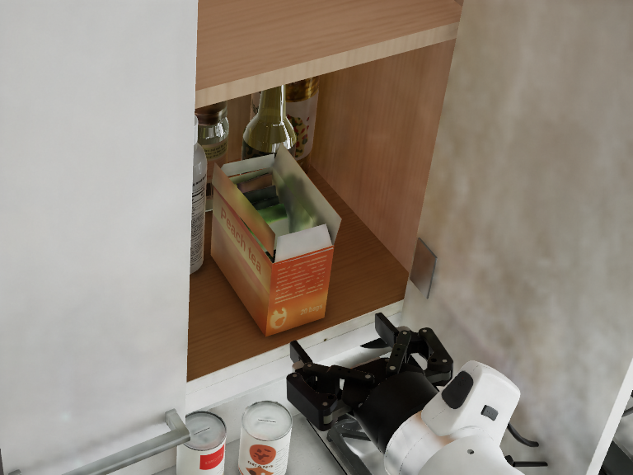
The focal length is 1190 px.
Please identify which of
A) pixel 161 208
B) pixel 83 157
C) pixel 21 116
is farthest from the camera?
pixel 161 208

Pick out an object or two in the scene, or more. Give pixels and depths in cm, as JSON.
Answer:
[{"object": "white label can", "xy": [264, 431], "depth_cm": 172.0}]

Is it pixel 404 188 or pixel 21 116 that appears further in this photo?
pixel 404 188

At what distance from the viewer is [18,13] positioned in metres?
0.805

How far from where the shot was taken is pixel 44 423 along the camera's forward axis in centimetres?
108.8

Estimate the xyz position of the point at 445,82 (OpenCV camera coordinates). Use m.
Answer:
(0.127, -0.153, 1.176)

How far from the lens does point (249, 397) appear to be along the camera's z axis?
70.34 inches

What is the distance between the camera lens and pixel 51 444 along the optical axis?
1113mm

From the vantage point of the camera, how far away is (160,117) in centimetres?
93.1

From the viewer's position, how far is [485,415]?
995mm

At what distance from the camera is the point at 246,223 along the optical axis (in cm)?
121.5

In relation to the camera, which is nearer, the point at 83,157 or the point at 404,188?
the point at 83,157

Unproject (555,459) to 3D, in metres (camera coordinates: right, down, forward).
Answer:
(0.226, 0.210, 1.127)

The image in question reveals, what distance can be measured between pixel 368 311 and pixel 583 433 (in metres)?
0.303

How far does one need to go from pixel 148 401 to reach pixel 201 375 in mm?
74

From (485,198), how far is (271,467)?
2.546 feet

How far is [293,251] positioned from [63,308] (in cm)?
27.0

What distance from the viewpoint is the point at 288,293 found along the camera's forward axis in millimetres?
1224
